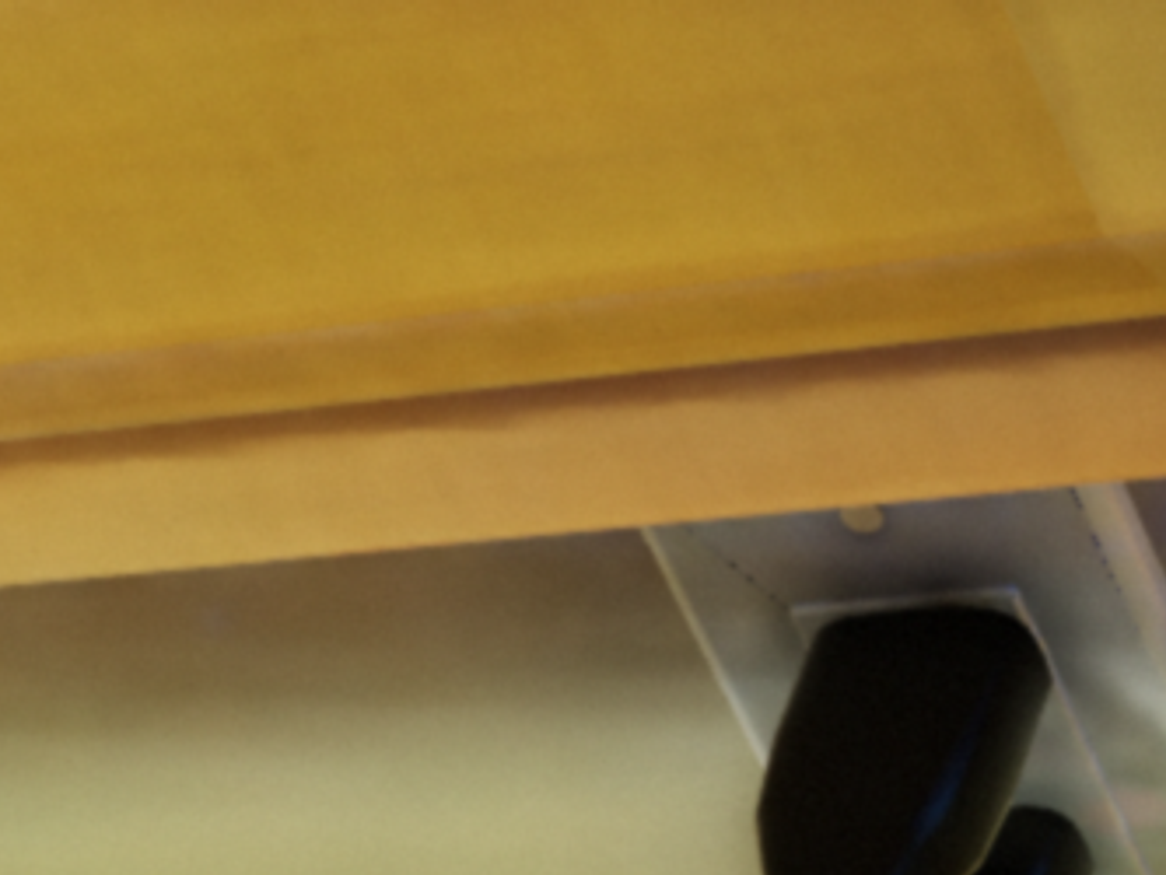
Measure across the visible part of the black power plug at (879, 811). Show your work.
Real size ≈ 3.1 cm
Endpoints: (766, 768), (986, 852)
Apparent size = √((986 − 766)² + (852 − 768)²) = 235 px
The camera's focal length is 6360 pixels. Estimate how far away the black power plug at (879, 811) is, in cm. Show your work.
Depth = focal length × real size / apparent size = 6360 × 3.1 / 235 = 83.9 cm
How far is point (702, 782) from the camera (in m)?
0.89
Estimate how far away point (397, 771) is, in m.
0.91
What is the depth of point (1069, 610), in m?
0.83
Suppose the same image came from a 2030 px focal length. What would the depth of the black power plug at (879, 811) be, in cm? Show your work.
Depth = focal length × real size / apparent size = 2030 × 3.1 / 235 = 26.8 cm
